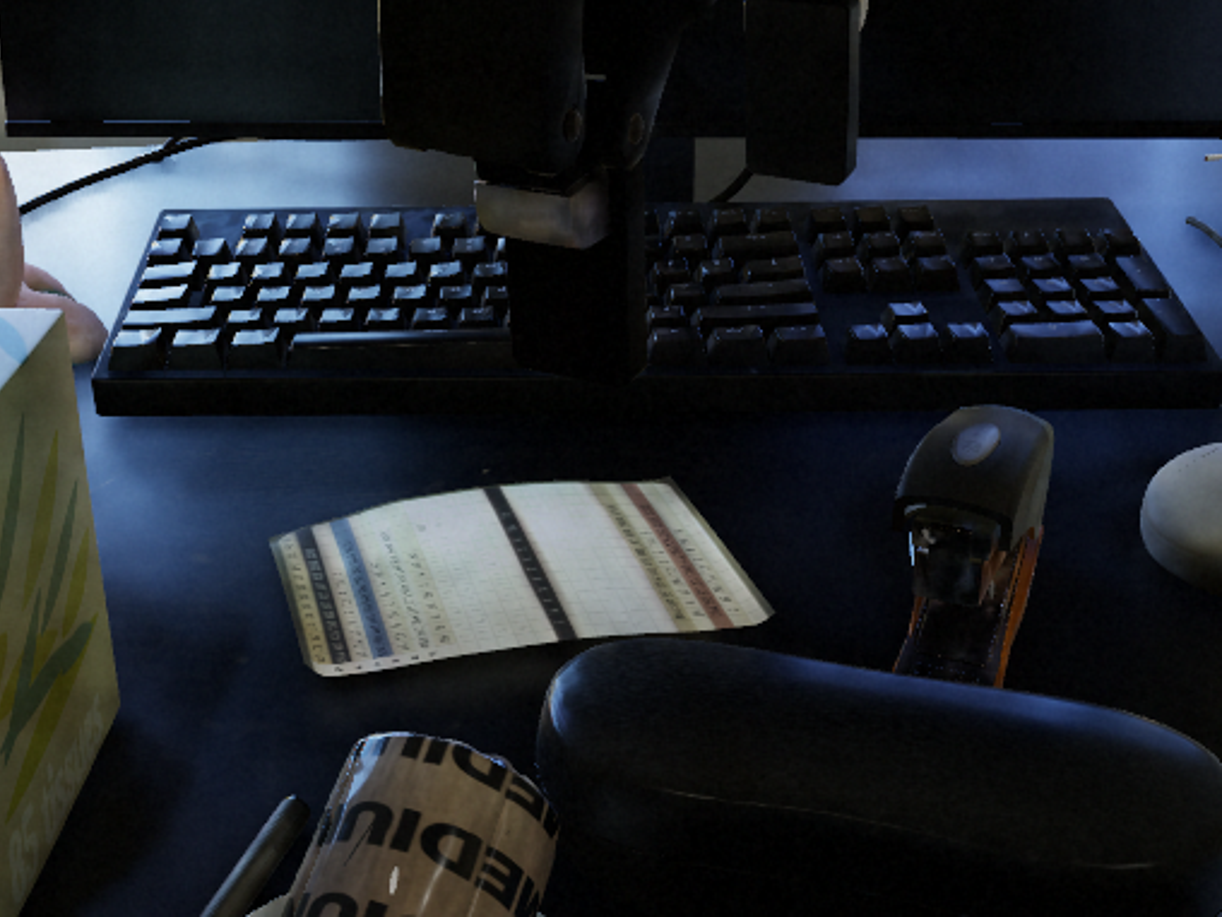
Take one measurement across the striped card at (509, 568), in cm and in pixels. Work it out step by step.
True size ≈ 14.9 cm
Edges: (286, 596), (721, 543)
Size in pixels = √((721 - 286)² + (596 - 543)²) = 438 px
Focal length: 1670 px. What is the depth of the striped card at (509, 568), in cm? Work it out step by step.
Depth = focal length × true size / size in pixels = 1670 × 14.9 / 438 = 56.8 cm
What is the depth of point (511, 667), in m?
0.511
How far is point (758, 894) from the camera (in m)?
0.394
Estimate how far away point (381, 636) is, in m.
0.518
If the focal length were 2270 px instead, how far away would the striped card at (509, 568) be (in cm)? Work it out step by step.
Depth = focal length × true size / size in pixels = 2270 × 14.9 / 438 = 77.2 cm
